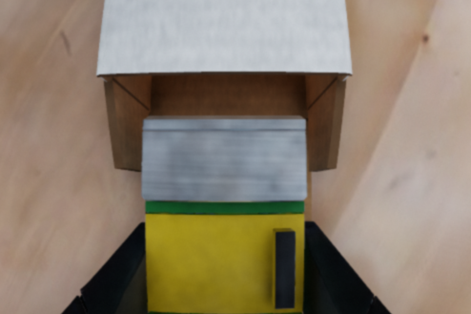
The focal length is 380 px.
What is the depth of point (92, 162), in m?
0.139
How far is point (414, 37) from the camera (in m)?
0.147
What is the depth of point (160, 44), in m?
0.088
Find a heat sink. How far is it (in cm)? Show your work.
Location: (268, 155)
Opposite edges: (142, 158), (306, 158)
Span in pixels = 306 − 142 = 164 px
Real span ≈ 4.2 cm
Distance = focal length × real span ÷ span in pixels = 380 × 4.2 ÷ 164 = 9.7 cm
